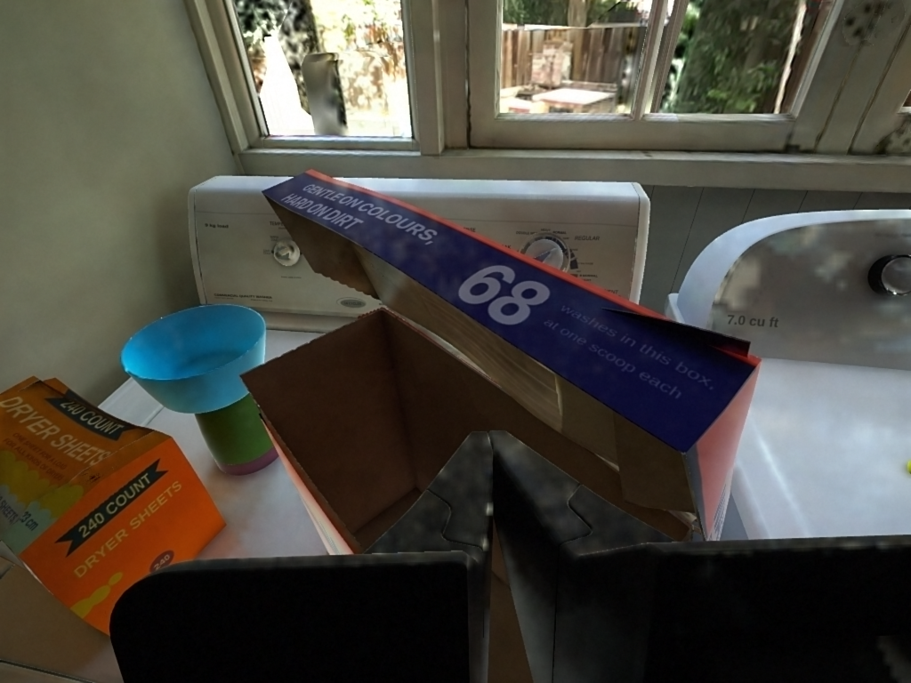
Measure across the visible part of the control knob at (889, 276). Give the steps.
True span: about 5.0 cm
Opposite edges: (889, 255), (889, 296)
Span in pixels = 296 - 255 = 41 px
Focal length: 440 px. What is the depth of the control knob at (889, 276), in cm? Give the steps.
Depth = focal length * true span / span in pixels = 440 * 5.0 / 41 = 53.7 cm
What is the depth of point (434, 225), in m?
0.159
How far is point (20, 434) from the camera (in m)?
0.347
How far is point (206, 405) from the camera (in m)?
0.377
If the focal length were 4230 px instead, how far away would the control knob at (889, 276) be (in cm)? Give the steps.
Depth = focal length * true span / span in pixels = 4230 * 5.0 / 41 = 515.9 cm
